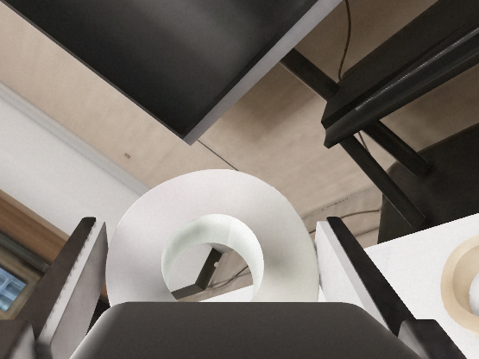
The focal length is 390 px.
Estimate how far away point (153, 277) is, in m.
0.12
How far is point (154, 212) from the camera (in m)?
0.13
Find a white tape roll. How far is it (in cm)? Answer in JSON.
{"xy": [289, 273], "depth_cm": 11.9}
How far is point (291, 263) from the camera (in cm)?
12.1
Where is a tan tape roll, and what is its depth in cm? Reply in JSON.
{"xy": [456, 283], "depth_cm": 36.8}
